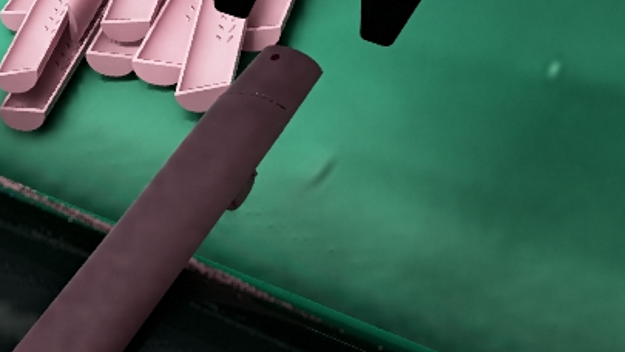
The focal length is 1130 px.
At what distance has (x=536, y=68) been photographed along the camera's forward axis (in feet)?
1.494

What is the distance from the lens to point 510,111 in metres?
0.446

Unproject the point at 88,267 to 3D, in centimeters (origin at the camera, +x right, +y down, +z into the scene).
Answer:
(-6.1, 2.5, 30.8)

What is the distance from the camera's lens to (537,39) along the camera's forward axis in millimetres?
465

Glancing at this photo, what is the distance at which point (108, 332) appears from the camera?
0.295m

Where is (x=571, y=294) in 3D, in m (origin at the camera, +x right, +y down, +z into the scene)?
(0.086, 0.039, 0.390)

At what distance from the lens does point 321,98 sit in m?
0.483

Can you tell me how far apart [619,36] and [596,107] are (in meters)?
0.036

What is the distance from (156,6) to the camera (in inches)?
21.02

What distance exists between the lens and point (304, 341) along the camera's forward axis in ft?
0.948

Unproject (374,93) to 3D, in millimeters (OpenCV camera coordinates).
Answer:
(26, -34, 475)

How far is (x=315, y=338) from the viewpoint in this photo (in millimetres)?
290

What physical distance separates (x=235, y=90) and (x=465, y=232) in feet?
0.393

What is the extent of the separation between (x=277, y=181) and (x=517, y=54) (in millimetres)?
109

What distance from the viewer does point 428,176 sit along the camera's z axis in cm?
43.9
